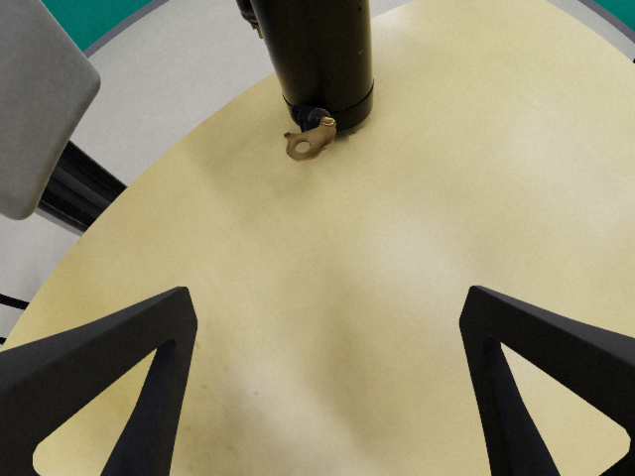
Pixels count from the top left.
Work out how much the end effector should move sideways and vertically to point at the spot at pixel (514, 142). Answer in cm. Roughly is fine. Right: 14 centimeters, then up: 3 centimeters.
How far off is the black motor housing at (324, 82) from the hand's fingertips? Answer in cm. Roughly is fine. About 13 centimeters.
What is the projected distance from the fingertips to the spot at pixel (620, 179) along the approach direction? Answer in cm. Roughly is fine. About 10 centimeters.
How much does the wrist need to advance for the fingertips to be even with the spot at pixel (565, 253)? Answer in cm. Roughly is fine. About 7 centimeters.
What distance along the pointing axis separates the jaws from the spot at pixel (514, 142)? Answer in cm. Roughly is fine. About 13 centimeters.
The spot at pixel (620, 179) is the target. How far do I shift sideways and vertically to align? Answer in cm. Roughly is fine. Right: 25 centimeters, then up: 3 centimeters.
Which side would I find the spot at pixel (565, 253) on relative to my fingers, left or right? Right.
